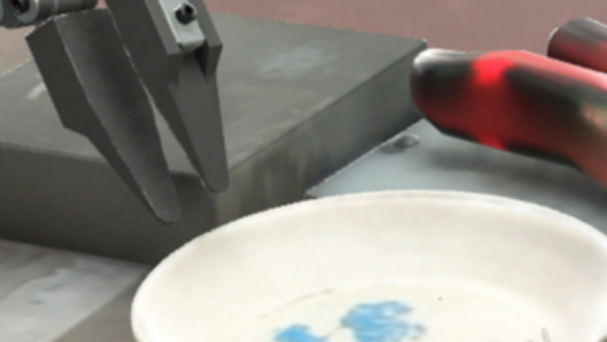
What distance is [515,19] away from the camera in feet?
9.721

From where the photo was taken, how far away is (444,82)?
103.2 centimetres

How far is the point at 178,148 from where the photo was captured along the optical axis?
1023 mm

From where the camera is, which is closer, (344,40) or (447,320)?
(447,320)

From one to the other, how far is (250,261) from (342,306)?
0.094 ft

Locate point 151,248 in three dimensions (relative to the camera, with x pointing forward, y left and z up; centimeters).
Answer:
(102.3, 4.0, -2.0)

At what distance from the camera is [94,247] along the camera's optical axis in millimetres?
1034

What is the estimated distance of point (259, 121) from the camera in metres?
1.034

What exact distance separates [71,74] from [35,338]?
68 mm

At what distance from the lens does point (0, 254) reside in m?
1.045

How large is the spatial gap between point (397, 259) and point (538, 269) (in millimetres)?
38

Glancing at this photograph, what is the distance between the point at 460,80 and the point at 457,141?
0.113 feet

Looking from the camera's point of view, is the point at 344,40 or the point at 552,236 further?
the point at 344,40

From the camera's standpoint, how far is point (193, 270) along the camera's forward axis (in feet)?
3.205

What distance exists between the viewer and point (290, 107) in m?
1.041

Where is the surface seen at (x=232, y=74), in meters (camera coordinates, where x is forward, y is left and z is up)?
(1.068, 0.019, 0.026)

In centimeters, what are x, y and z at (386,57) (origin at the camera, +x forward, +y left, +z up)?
(106.8, -2.3, 3.1)

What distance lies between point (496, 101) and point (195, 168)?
0.319 feet

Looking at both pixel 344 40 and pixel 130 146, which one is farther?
pixel 344 40

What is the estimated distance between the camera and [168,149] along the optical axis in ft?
3.355

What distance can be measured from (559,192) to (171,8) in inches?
4.76
